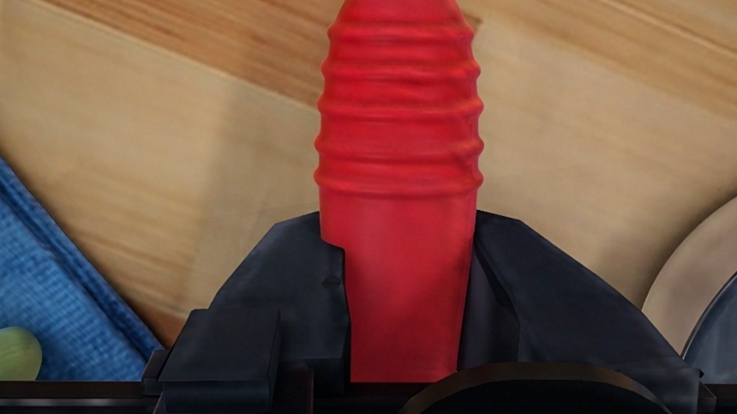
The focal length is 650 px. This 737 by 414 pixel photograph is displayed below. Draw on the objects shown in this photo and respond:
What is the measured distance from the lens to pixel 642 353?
0.07 metres

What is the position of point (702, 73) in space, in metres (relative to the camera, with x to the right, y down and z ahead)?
(0.072, -0.029, 0.144)

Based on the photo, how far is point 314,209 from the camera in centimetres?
15.0

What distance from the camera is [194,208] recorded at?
0.490 ft

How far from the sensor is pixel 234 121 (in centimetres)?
14.3

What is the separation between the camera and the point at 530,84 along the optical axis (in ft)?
0.47

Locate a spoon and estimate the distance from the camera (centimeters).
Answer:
(407, 275), 9.4 centimeters

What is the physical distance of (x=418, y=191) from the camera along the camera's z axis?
0.09 metres

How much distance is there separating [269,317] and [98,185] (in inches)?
3.66

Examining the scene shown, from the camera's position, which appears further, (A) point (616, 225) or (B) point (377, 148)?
(A) point (616, 225)

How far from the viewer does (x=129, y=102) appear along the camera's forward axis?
0.14 meters

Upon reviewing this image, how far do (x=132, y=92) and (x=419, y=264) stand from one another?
82 millimetres

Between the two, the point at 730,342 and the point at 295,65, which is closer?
the point at 295,65

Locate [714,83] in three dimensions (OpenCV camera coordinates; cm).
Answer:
(7.5, -2.7, 14.5)

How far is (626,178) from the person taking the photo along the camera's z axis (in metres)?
0.15

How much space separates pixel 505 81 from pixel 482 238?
0.196 ft

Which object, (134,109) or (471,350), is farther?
(134,109)
